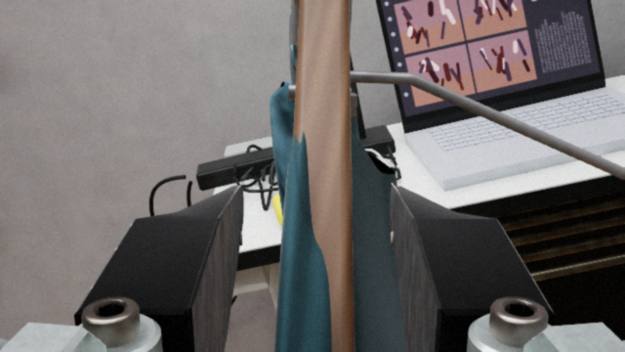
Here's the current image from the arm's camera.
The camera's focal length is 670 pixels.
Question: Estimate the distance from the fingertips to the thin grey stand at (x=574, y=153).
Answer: 15.6 cm

